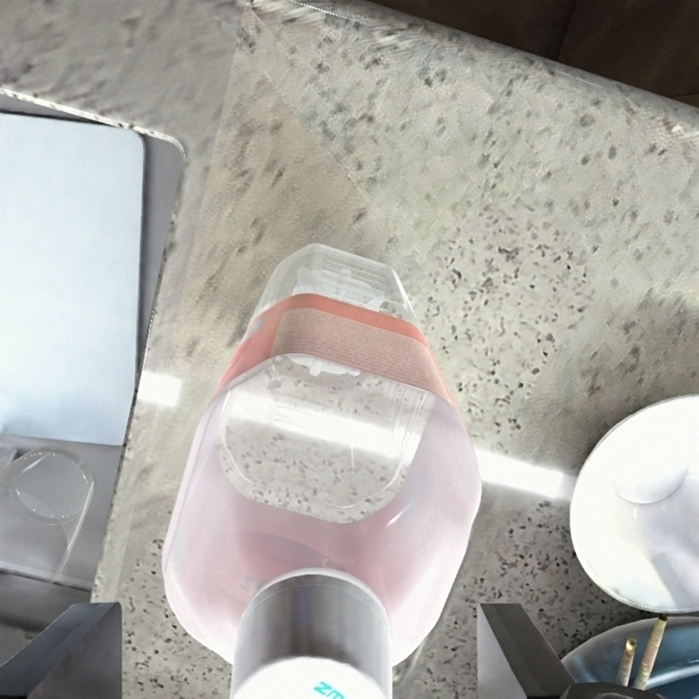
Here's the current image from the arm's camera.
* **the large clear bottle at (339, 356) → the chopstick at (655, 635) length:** 9.0 inches
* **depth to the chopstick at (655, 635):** 13.0 inches
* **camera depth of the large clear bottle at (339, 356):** 7.9 inches
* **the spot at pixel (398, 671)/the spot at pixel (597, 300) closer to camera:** the spot at pixel (597, 300)
